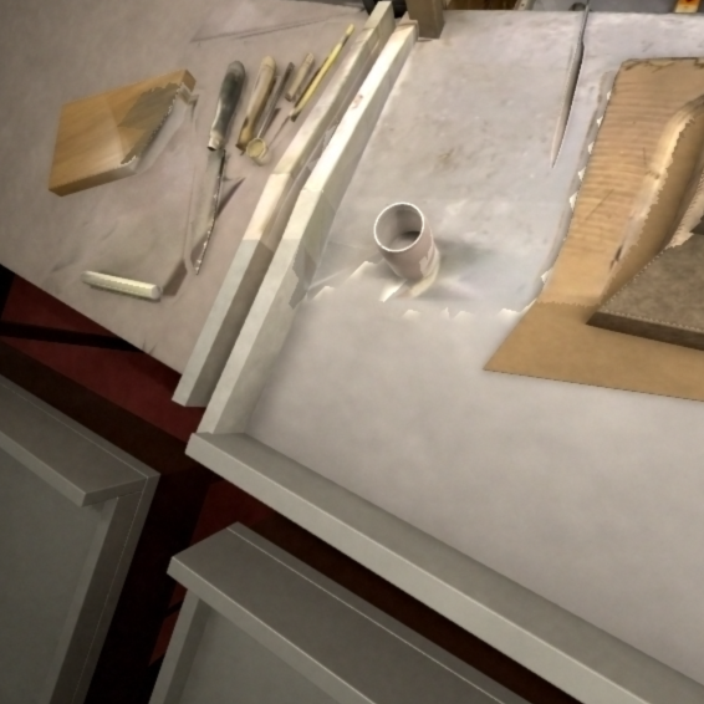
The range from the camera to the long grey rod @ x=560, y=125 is 38.3cm.
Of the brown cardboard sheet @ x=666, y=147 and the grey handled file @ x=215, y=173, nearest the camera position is the brown cardboard sheet.
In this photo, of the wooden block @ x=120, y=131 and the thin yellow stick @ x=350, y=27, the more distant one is the wooden block.
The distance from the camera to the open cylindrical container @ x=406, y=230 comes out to 40.6cm.
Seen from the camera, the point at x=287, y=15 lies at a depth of 52.4cm.
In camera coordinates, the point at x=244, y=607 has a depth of 34.8cm.
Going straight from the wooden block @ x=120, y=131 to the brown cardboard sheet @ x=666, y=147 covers 73.6cm.
